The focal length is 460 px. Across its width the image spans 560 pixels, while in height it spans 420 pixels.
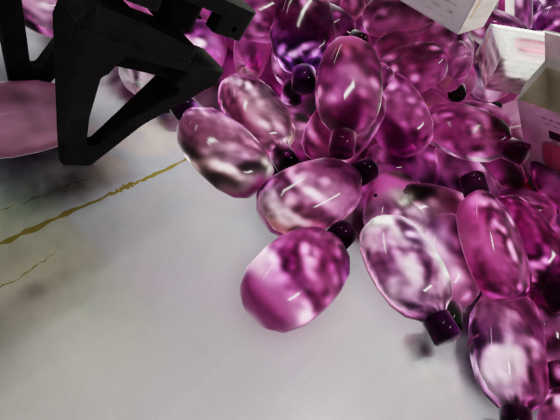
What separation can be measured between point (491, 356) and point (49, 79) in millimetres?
260

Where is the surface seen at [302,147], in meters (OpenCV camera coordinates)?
(0.015, -0.041, 0.299)

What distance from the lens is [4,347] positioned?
0.168 metres

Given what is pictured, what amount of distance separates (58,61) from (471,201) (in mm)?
202

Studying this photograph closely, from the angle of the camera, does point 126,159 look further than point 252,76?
No

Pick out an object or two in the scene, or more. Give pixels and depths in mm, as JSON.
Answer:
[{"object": "pink bottle", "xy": [7, 113], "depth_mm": 209}]

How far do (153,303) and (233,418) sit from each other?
57 mm

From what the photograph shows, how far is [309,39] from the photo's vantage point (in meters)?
0.269

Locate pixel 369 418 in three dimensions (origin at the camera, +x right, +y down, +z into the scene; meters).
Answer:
(0.038, 0.088, 0.193)

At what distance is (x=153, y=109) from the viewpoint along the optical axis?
20.8 cm

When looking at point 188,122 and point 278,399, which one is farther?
point 188,122

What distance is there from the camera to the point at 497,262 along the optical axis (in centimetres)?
22.1

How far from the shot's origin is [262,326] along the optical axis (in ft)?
0.655

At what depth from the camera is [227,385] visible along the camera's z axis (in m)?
0.183

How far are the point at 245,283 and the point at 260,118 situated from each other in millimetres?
110

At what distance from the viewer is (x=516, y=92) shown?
0.346m

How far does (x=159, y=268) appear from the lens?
0.208 m
